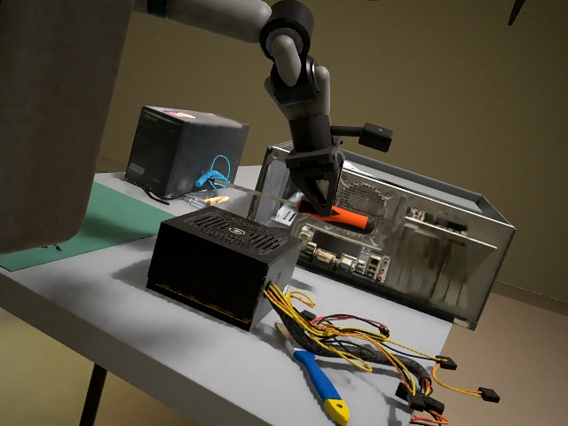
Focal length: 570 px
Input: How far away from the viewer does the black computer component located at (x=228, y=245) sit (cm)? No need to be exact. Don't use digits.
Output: Sixty-six centimetres.
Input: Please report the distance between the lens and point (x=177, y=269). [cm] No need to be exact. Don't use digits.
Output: Sixty-seven centimetres.
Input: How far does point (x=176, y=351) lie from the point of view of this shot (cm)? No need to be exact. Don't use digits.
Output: Fifty-seven centimetres.
